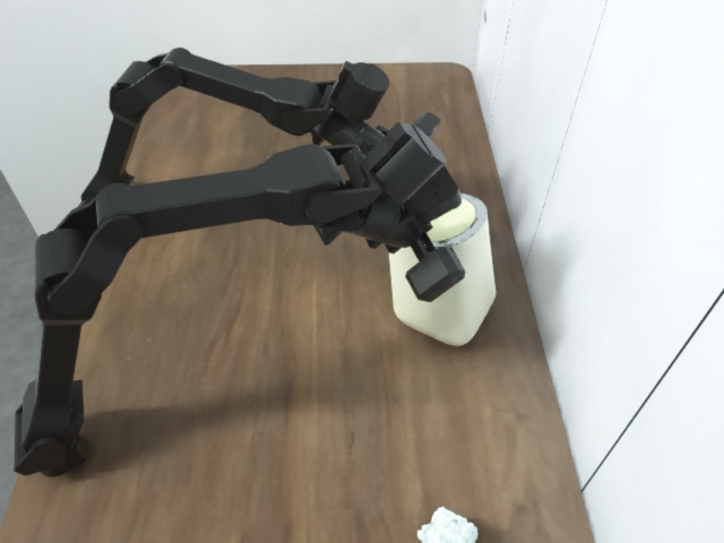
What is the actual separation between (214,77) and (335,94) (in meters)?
0.172

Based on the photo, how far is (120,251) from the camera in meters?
0.569

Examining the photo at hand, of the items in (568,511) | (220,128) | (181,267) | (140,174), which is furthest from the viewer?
(220,128)

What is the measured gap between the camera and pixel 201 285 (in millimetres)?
1017

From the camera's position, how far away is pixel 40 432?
2.347 ft

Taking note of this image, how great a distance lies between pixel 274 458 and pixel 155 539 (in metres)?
0.170

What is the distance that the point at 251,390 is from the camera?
89.0 centimetres

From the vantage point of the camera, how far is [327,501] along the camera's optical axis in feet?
2.580

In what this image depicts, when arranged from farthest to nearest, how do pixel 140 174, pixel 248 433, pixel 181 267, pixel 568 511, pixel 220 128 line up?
1. pixel 220 128
2. pixel 140 174
3. pixel 181 267
4. pixel 248 433
5. pixel 568 511

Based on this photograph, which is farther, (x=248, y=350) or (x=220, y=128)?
(x=220, y=128)

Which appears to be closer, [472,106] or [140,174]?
[140,174]

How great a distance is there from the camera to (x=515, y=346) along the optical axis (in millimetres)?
940

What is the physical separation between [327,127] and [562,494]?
1.930ft

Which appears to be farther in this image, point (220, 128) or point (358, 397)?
point (220, 128)

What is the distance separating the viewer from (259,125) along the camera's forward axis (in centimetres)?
130.2

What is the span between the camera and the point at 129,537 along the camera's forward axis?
0.757m

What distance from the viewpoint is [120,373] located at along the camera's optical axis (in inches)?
35.73

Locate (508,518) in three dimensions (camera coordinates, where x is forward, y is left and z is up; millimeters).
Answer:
(773, -183, -308)

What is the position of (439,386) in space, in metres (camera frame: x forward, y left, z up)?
(0.896, -0.112, -0.166)

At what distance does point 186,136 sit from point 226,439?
0.691 meters

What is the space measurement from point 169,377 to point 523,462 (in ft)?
1.678

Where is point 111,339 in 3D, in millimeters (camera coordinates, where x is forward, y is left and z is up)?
(946, 383, -105)

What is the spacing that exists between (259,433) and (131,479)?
0.562 ft
